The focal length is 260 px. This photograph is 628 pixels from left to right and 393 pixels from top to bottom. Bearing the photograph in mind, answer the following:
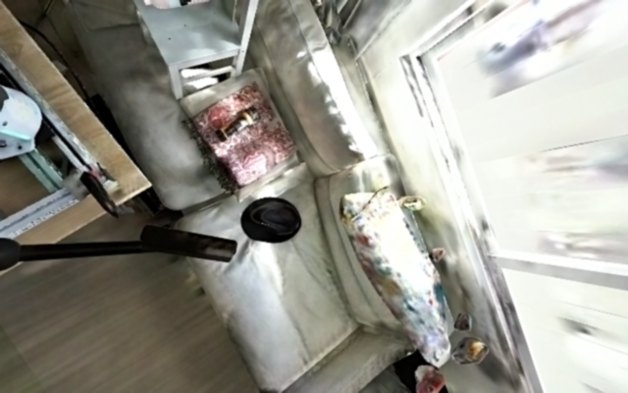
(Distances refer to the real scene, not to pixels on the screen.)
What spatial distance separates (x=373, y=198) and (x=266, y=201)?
0.504 m

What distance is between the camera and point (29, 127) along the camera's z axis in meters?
0.599

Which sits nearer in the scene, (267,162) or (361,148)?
(361,148)

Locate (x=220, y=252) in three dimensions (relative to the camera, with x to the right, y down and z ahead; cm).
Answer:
(-18.7, 11.2, 51.1)

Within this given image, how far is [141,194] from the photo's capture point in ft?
4.348

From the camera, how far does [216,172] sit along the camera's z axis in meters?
1.069

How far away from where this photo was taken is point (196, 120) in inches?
40.92

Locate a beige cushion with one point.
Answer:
(215, 92)

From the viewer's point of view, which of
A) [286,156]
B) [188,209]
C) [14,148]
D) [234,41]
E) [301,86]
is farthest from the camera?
[188,209]

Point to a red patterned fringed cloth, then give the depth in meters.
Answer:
(256, 145), 1.091 meters

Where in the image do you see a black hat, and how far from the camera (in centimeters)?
[267, 215], 110.2 centimeters

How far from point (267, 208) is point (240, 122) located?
37.8 cm

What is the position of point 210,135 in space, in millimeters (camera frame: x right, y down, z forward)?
(-427, -253, 1057)

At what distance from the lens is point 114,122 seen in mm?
1309

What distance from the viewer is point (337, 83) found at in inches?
39.15

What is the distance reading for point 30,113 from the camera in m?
0.598

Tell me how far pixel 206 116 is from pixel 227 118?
0.081m

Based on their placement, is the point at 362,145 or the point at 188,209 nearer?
the point at 362,145

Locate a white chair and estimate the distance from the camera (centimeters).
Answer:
(206, 37), 88.2 centimeters

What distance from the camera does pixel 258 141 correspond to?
1107 millimetres

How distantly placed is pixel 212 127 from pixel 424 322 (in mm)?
1142
